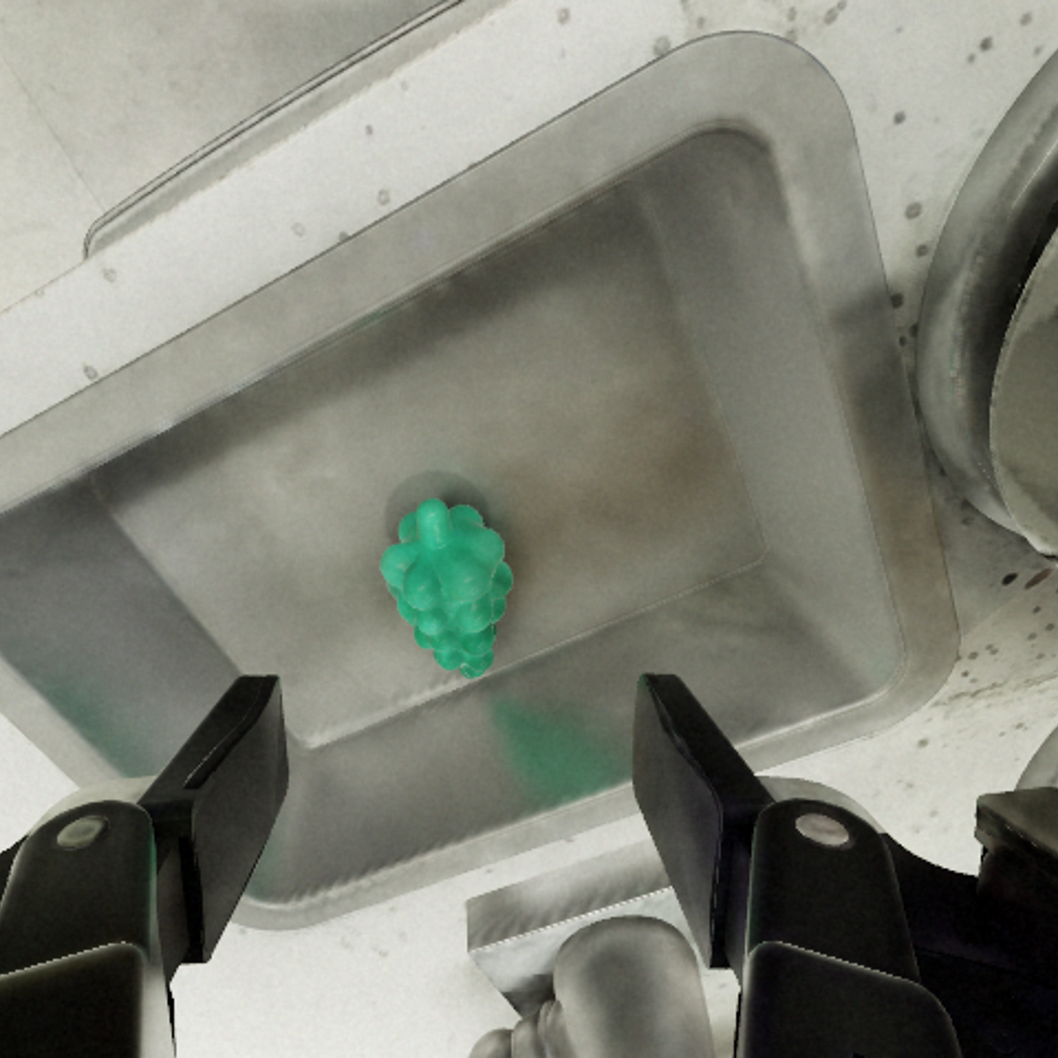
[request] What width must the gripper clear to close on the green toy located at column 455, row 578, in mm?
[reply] 45 millimetres.
